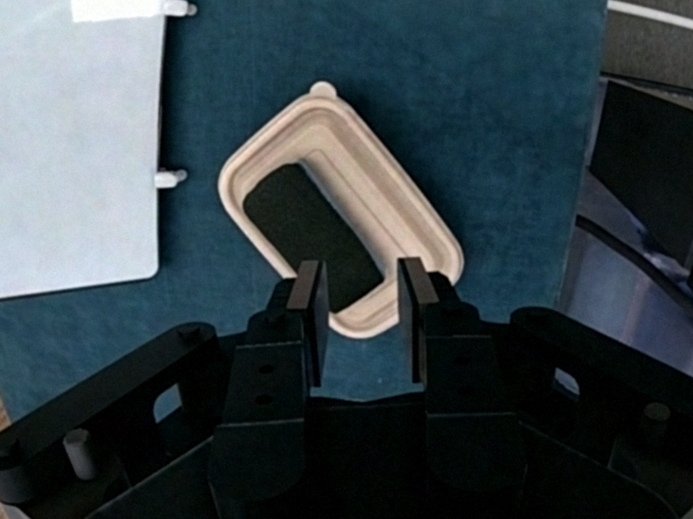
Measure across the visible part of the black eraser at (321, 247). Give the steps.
True size ≈ 11.3 cm
Endpoints: (266, 175), (361, 299)
Size in pixels = √((361 - 266)² + (299 - 175)²) = 156 px
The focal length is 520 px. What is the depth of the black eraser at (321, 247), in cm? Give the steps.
Depth = focal length × true size / size in pixels = 520 × 11.3 / 156 = 37.7 cm
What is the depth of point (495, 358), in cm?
8.5
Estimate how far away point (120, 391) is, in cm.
8.6
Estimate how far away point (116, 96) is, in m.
0.367
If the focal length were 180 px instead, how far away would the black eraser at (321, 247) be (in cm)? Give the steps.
Depth = focal length × true size / size in pixels = 180 × 11.3 / 156 = 13.0 cm
